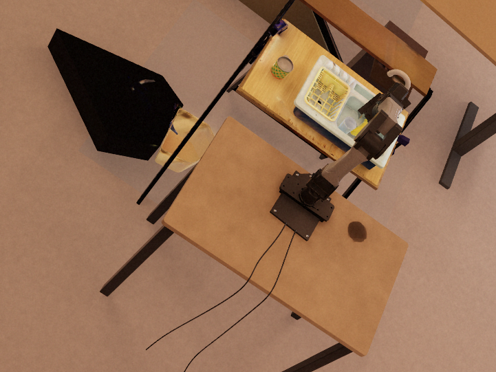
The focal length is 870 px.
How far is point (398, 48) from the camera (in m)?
3.314
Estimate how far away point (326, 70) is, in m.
3.055
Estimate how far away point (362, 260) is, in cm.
292.7
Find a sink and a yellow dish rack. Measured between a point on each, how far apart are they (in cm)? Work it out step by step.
Sink: at (361, 96), depth: about 309.5 cm
Yellow dish rack: at (325, 75), depth: about 304.5 cm
Gap across the image: about 14.4 cm
Depth gap = 309.5 - 304.5 = 5.0 cm
Distance = sqrt(gap across the image^2 + depth gap^2) = sqrt(14.4^2 + 5.0^2) = 15.2 cm
